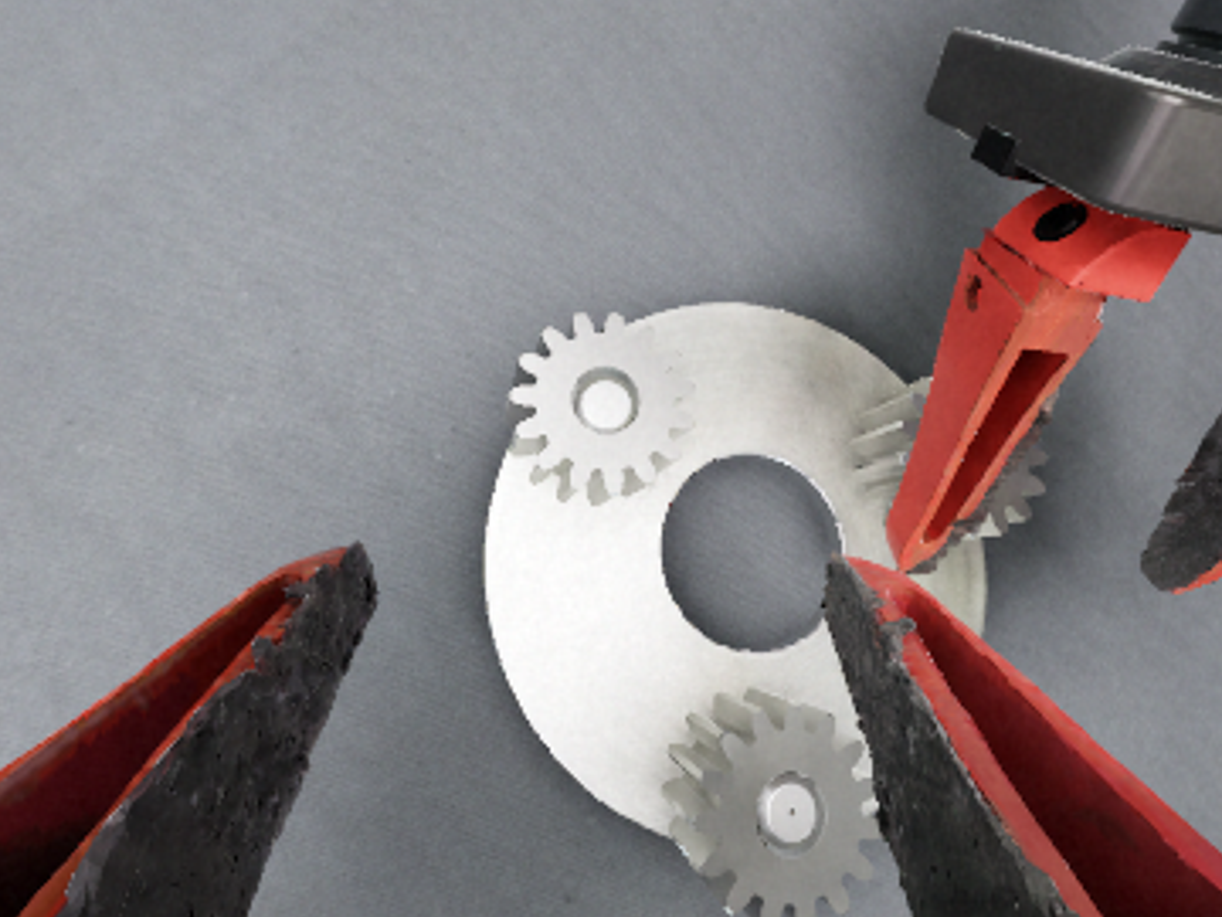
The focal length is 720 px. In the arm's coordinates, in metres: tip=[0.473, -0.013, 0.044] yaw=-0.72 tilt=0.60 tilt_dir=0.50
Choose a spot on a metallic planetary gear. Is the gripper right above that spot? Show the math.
Metallic planetary gear: pixel (724, 755)
Spot straight below the gripper: (549, 593)
Error right in the image ≈ 0.035 m
Error up in the image ≈ -0.033 m
Image right, in the arm's axes = (cos(yaw), sin(yaw)) = (cos(-0.72), sin(-0.72)) = (0.752, -0.659)
Image up, in the arm's axes = (-sin(yaw), cos(yaw)) = (0.659, 0.752)
Move = error right · image right + error up · image up = 0.035 · (0.752, -0.659) + (-0.033) · (0.659, 0.752) = (0.005, -0.048) m
Goal = tip + move = (0.473, -0.013) + (0.005, -0.048) = (0.478, -0.061) m
Length of the move = √(0.005² + (-0.048)²) = 0.048 m
Lined up (within 0.02 m)? 0.048 ≥ 0.02, so no
